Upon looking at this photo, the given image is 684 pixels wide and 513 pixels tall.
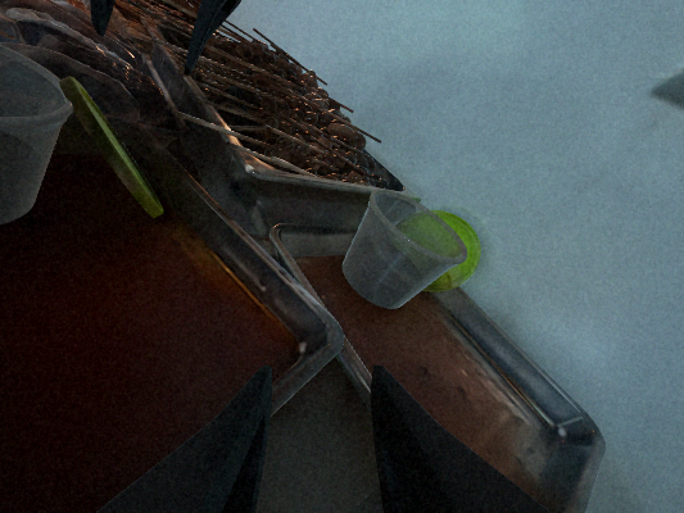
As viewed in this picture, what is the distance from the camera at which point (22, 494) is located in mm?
135

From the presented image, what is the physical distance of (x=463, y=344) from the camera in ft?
1.442

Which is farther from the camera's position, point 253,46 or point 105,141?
point 253,46

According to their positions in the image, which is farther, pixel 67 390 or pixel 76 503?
pixel 67 390

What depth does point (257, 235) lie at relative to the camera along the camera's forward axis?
385 mm

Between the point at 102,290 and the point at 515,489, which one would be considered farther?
the point at 102,290

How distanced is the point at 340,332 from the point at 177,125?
1.255 feet

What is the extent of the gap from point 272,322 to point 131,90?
1.239 ft

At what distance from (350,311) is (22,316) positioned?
0.923 feet

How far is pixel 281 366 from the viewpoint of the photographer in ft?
0.848

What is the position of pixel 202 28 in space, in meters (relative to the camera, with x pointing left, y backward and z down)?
(0.081, -0.178, -0.130)

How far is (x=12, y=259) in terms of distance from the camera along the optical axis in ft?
0.683

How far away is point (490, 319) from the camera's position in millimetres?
453

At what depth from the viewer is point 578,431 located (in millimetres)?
380

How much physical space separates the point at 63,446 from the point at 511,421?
39.9cm

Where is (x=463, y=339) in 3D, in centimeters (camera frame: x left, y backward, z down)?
(-16.2, -44.9, 11.2)

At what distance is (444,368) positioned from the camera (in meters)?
0.378
